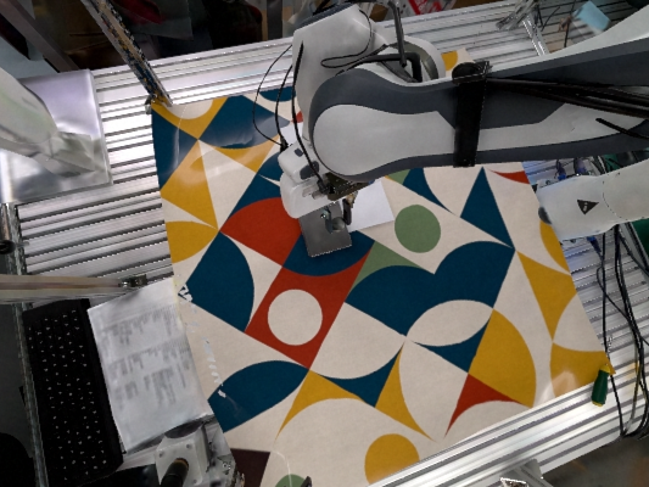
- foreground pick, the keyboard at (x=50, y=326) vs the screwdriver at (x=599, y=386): the keyboard
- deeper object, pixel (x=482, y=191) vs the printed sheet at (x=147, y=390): pixel (x=482, y=191)
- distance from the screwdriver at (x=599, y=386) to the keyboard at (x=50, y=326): 1204 mm
